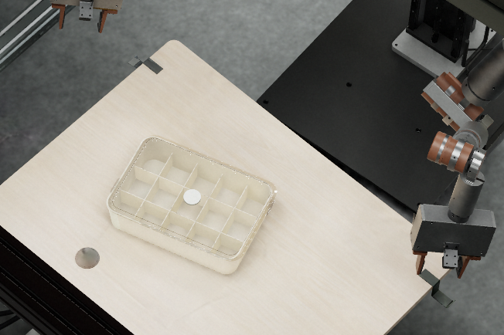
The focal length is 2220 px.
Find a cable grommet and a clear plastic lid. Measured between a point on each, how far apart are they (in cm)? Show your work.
Cable grommet: at (88, 254), depth ≈ 450.0 cm
Clear plastic lid: at (220, 209), depth ≈ 448.0 cm
Gap across the image ≈ 28.4 cm
Depth gap = 450.0 - 448.0 = 2.0 cm
Total distance = √(gap across the image² + depth gap²) = √(28.4² + 2.0²) = 28.5 cm
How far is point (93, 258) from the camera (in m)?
4.50
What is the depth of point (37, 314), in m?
2.78
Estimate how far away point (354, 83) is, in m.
5.05
